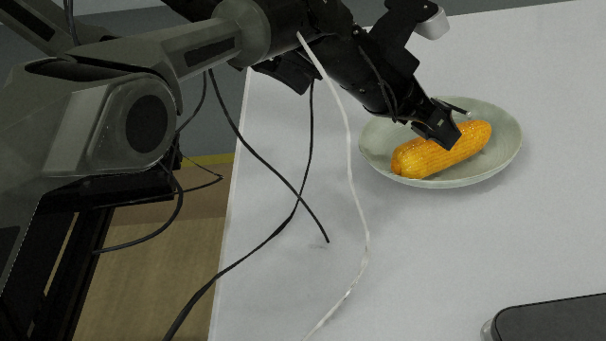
The distance between the lens and the spot at x=59, y=290 is 79.9 cm.
The scene depth at the spot at x=191, y=184 is 228.7 cm.
From the viewpoint of this photo, the spot at x=209, y=51 is 53.2 cm away.
The range from the camera to the spot at x=371, y=140 is 88.0 cm.
Of the two, the spot at x=24, y=176 and the spot at x=220, y=145, the one nearest the camera is the spot at x=24, y=176.
